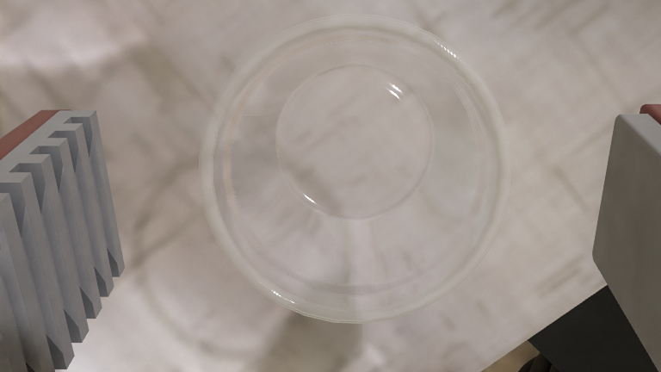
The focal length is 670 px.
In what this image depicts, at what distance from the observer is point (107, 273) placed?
7.5 cm

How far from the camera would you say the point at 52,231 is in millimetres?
62

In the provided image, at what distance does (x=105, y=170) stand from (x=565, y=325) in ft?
2.113

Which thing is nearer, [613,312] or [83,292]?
[83,292]

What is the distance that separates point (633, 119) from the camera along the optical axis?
0.069 m

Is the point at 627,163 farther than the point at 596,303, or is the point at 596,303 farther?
the point at 596,303

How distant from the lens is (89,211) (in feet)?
0.232

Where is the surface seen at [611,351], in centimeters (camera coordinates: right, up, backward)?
(27.4, -16.1, -65.4)

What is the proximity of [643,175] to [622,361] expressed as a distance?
2.186 feet

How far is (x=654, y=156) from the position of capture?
0.062m

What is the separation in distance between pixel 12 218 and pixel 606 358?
68.9 cm

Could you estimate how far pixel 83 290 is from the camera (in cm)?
7.0

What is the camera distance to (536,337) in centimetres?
65.4

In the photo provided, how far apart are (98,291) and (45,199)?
16mm

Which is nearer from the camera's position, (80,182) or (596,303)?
(80,182)

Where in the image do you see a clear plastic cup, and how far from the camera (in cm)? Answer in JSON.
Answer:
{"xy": [321, 151], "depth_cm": 13.4}

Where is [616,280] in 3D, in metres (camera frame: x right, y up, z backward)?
(0.030, -0.010, -0.071)

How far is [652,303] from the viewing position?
6.2 centimetres
